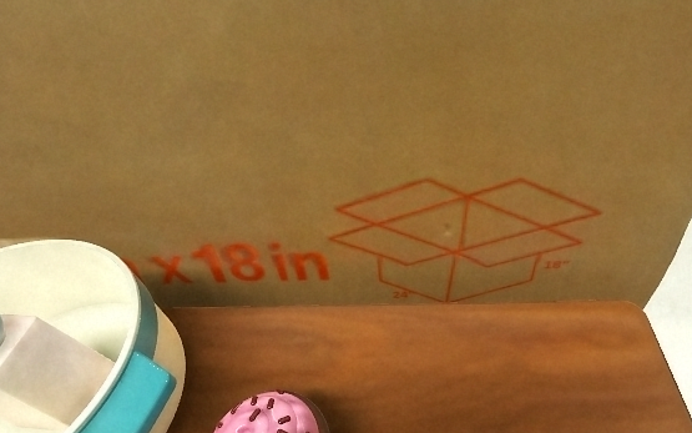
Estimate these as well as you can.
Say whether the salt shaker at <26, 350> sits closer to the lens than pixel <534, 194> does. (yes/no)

yes

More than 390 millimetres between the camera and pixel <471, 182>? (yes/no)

no

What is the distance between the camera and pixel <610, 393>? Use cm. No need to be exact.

18

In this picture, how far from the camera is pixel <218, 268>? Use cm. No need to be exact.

28

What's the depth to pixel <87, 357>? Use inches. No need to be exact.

8

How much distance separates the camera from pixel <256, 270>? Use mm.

276

